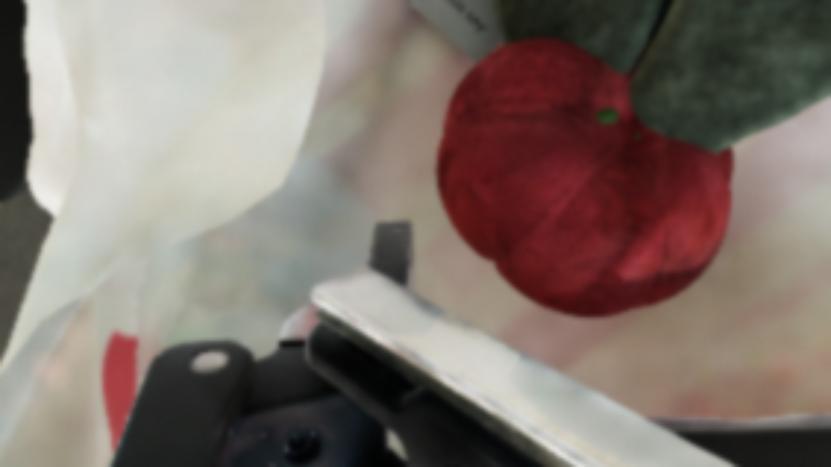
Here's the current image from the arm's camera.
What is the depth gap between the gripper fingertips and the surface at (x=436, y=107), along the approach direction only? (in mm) 95 mm
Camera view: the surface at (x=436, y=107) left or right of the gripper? left
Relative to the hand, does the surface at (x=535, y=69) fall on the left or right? left
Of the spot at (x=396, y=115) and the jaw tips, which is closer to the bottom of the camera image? the jaw tips
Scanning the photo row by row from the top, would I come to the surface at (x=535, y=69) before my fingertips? yes
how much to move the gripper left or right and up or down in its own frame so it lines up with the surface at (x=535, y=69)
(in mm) left: 14 mm; up: 28 mm
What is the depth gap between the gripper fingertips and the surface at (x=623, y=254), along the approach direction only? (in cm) 0.9 cm
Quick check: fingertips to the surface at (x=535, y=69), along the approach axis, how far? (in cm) 3.6 cm
